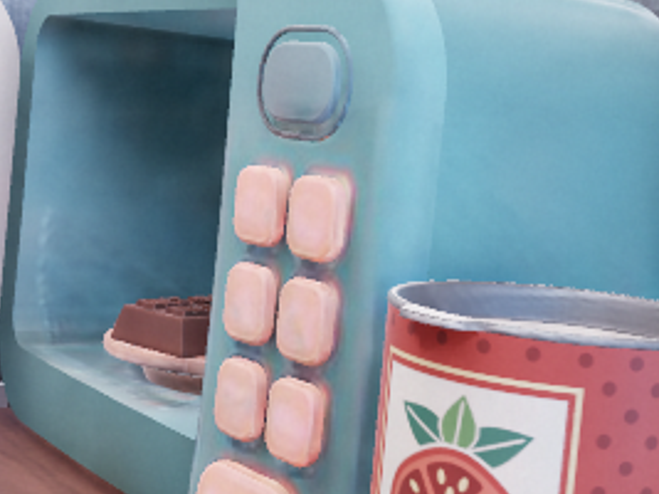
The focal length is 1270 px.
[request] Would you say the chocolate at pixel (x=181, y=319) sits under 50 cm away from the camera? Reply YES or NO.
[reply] YES.
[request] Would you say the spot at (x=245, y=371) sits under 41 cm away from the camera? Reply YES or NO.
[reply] YES.
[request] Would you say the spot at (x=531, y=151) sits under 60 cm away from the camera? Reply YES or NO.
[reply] YES.
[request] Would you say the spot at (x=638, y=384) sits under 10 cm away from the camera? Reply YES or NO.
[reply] NO.
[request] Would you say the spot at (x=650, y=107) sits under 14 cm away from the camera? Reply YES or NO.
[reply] NO.
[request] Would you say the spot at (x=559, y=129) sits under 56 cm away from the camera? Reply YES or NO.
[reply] YES.
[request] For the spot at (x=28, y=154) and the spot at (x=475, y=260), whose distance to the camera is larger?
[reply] spot at (x=28, y=154)
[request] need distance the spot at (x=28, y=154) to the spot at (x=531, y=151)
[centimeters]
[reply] 21.9
